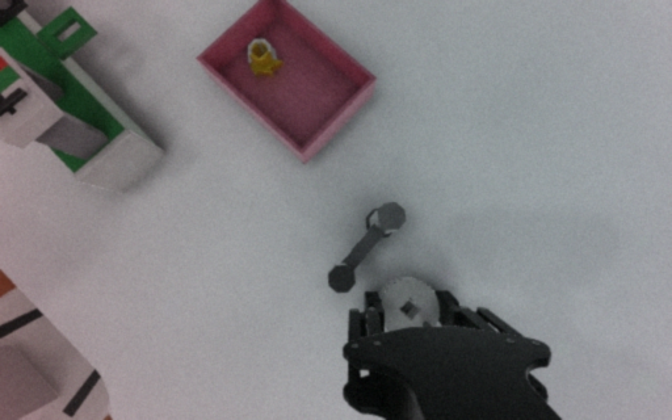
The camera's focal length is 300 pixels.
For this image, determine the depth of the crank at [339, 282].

approx. 15.2cm

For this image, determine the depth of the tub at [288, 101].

approx. 22.1cm

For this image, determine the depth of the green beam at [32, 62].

approx. 18.5cm

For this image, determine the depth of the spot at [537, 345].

approx. 13.0cm

